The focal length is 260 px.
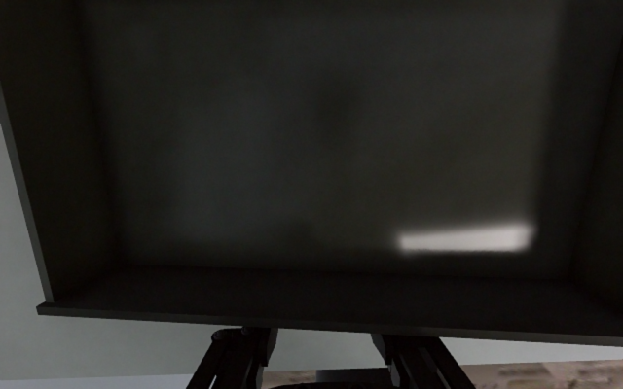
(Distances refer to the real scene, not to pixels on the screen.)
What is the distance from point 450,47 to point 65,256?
0.181 m

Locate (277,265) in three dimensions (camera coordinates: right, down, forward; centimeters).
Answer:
(-1.7, 3.6, 13.2)

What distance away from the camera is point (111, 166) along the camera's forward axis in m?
0.127

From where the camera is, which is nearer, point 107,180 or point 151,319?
point 151,319

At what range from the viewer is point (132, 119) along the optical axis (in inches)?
4.77

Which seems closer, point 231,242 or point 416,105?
point 416,105

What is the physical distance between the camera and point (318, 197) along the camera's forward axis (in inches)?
4.81

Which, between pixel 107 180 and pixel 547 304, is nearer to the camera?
pixel 547 304

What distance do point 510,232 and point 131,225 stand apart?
18.3 centimetres

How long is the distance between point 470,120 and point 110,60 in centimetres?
15.9

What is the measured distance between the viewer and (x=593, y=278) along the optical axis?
4.28 inches

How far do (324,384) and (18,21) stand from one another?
159 millimetres

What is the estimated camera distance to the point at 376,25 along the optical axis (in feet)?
0.344

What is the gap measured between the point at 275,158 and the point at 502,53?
0.333 feet

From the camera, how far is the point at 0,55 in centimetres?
8.8

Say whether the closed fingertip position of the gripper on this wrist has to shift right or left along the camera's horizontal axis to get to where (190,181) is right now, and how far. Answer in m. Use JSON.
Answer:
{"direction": "left", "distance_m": 0.064}

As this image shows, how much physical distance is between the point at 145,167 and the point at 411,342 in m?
0.137

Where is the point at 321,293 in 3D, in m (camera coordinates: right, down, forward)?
(0.004, 0.042, 0.112)

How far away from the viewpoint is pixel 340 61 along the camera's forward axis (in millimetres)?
109

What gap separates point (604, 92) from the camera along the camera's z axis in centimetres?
10.3

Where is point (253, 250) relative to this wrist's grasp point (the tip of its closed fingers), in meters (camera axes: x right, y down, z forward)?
(-0.034, -0.026, 0.002)

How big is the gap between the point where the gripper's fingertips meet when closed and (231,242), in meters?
0.055

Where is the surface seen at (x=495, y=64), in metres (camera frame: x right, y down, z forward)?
(0.074, -0.052, 0.104)

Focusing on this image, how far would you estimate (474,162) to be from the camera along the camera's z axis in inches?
4.46
